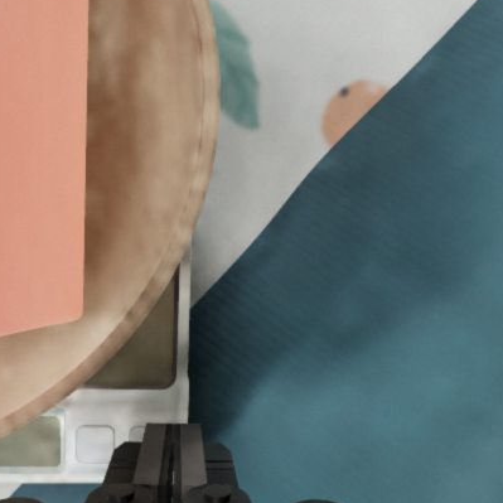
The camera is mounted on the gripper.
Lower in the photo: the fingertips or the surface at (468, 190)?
The fingertips.
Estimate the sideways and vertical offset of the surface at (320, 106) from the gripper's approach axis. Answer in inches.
Right by 1.7 in, up by 3.6 in.
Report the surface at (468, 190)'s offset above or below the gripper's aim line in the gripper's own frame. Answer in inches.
Up by 2.7 in.
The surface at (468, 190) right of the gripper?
Yes.
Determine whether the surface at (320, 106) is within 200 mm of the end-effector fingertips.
Yes.
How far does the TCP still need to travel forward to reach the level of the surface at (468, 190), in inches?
1.3 in.
